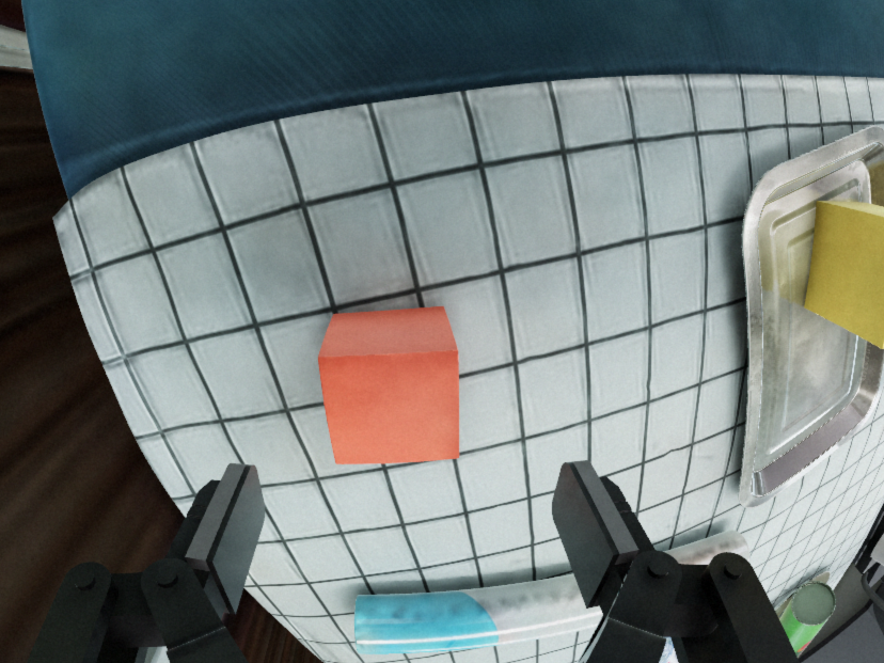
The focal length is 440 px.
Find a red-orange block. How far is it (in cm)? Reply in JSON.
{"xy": [401, 404], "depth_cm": 16.1}
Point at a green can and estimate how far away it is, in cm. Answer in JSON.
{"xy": [805, 587], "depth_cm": 30.0}
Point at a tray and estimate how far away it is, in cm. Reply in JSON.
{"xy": [800, 395], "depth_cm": 21.9}
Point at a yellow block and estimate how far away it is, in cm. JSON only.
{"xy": [871, 288], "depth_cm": 14.0}
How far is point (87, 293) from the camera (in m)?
0.19
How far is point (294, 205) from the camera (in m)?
0.18
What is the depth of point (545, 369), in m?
0.21
